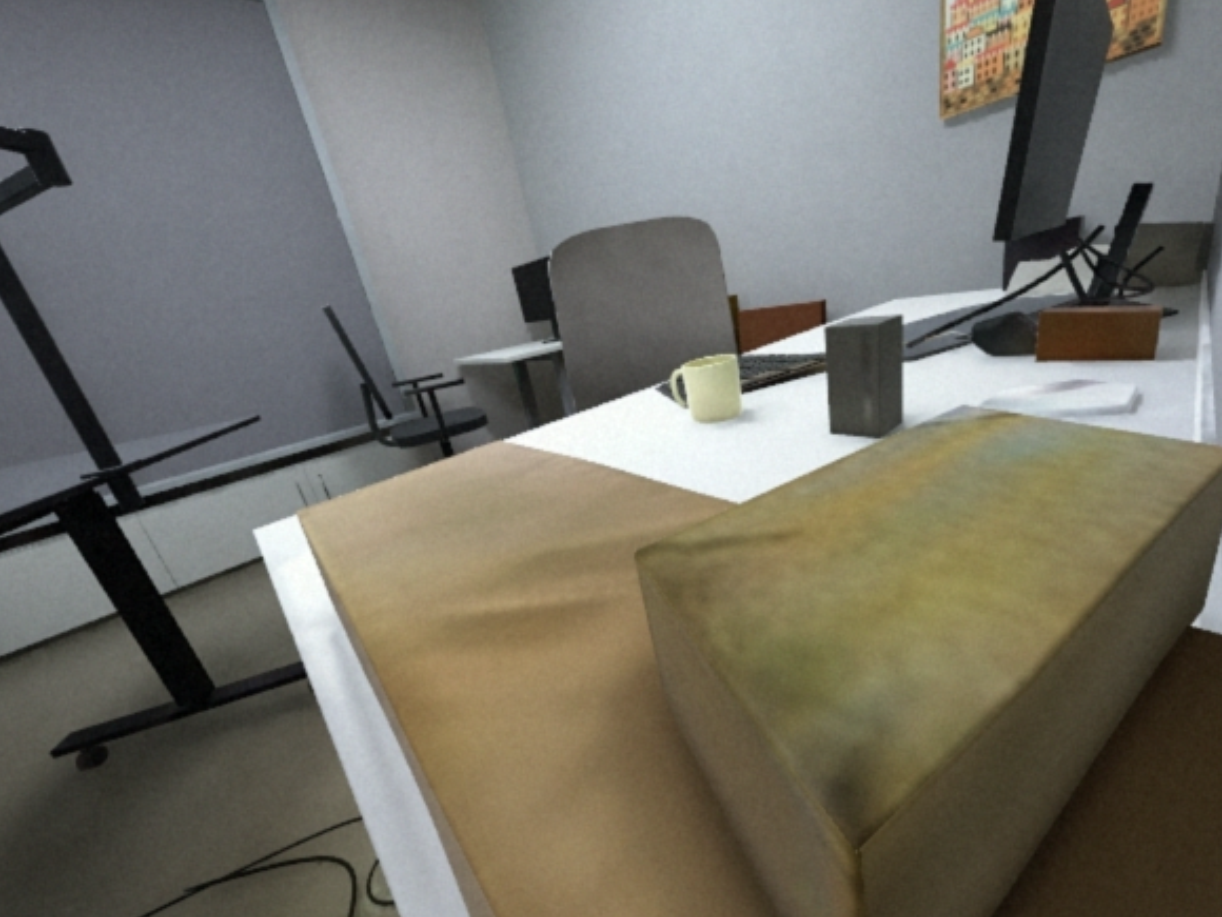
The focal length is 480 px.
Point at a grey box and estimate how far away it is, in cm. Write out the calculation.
Position in the image: (877, 391)
Edge pixels: (863, 316), (863, 435)
Apparent size = 435 - 316 = 119 px
Physical size ≈ 12.4 cm
Distance from the camera = focal length * physical size / apparent size = 480 * 12.4 / 119 = 50.0 cm
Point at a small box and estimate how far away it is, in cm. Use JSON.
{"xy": [974, 578], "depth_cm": 9.1}
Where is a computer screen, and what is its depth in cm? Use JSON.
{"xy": [1069, 57], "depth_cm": 68.8}
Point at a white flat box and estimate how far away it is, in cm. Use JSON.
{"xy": [1071, 393], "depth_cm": 50.6}
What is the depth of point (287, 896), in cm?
88.7
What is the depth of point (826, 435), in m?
0.541
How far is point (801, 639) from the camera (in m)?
0.083
